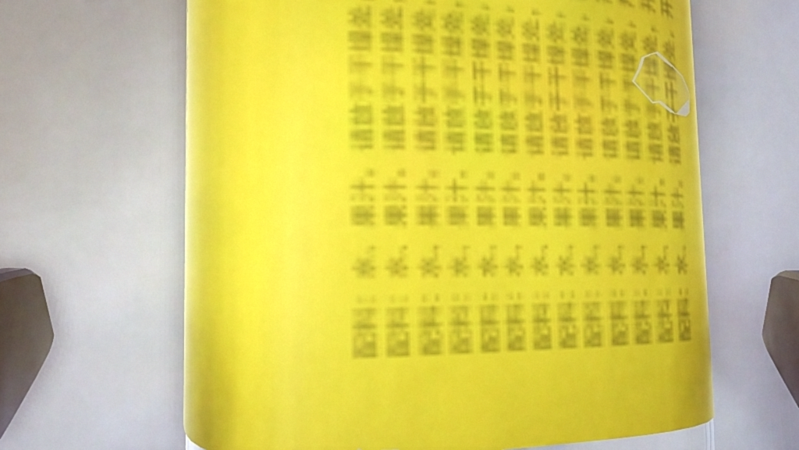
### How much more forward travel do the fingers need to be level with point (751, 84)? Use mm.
78 mm

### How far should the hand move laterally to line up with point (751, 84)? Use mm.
right by 73 mm

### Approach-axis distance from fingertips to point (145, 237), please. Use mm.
30 mm

